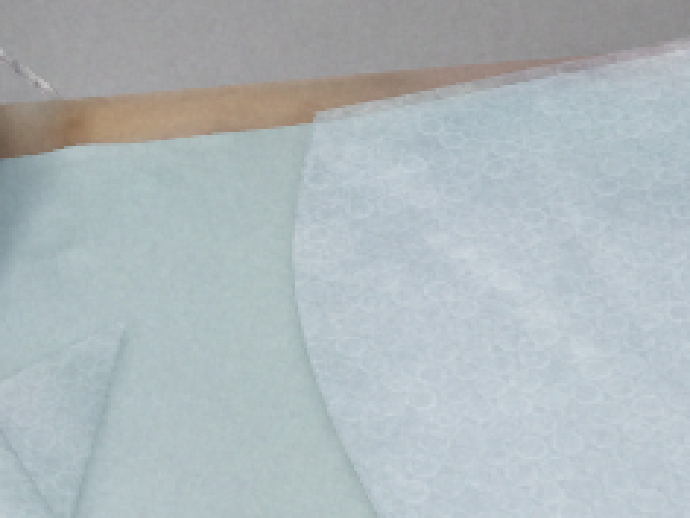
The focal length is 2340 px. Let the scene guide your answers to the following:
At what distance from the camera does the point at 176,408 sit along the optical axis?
619mm

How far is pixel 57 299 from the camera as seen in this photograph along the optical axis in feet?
2.144

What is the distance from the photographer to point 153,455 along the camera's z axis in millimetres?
606

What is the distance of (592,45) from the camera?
5.301 feet

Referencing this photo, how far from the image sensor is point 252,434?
0.611 meters

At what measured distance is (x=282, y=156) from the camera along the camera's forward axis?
69.8cm

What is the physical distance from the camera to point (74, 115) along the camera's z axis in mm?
721
